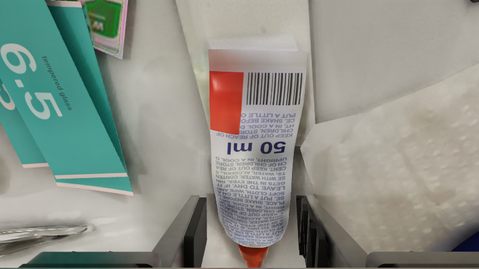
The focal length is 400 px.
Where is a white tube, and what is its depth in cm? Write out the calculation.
Location: (263, 95)
Opposite edges: (211, 148), (294, 148)
Span in pixels = 294 - 211 = 83 px
Physical span ≈ 3.2 cm
Distance from the camera = focal length × physical span / span in pixels = 400 × 3.2 / 83 = 15.4 cm
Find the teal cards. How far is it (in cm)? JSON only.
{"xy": [47, 89], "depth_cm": 14.4}
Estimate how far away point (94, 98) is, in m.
0.150
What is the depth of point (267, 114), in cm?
14.7
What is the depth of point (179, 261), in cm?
11.1
